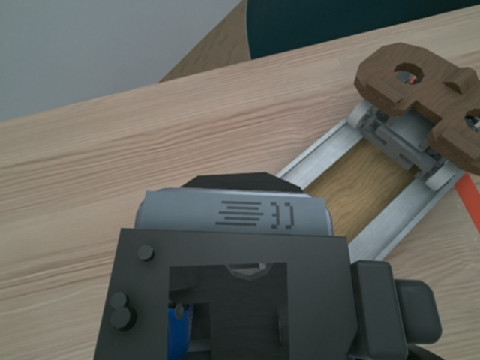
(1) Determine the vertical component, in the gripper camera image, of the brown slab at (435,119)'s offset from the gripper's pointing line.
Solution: 3.8 in up
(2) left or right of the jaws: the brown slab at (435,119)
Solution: right
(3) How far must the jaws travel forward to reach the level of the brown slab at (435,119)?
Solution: 4.7 in
